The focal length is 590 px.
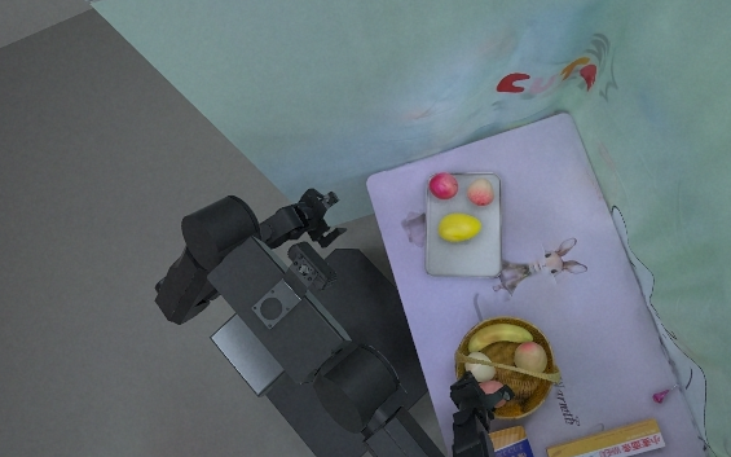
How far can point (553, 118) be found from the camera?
1715 millimetres

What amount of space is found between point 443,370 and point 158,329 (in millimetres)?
1413

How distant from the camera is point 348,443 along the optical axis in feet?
6.852

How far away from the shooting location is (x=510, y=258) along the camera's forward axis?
164.9 cm

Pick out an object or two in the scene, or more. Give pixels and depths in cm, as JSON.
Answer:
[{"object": "curved fruit", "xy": [493, 332], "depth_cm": 156.3}, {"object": "yellow mango", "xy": [462, 222], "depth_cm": 162.9}, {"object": "red apple", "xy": [439, 183], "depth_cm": 163.1}, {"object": "noodle box", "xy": [576, 452], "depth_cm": 148.9}]

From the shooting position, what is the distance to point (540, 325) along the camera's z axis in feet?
5.249

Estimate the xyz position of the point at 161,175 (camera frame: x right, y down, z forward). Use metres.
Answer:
(-0.911, -0.237, 2.673)

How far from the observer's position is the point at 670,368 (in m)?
1.532

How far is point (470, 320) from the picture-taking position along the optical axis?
5.344 ft

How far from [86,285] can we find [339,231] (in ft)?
5.263

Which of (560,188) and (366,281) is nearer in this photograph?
(560,188)

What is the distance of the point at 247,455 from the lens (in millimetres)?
2365

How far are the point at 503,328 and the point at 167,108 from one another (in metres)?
1.914

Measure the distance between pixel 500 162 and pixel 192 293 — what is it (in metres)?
0.927

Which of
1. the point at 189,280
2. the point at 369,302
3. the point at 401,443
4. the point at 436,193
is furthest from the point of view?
the point at 369,302

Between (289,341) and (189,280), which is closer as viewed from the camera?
(289,341)

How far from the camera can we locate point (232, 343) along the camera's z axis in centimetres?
118.3

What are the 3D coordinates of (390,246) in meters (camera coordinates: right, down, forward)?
(0.071, 0.052, 1.704)
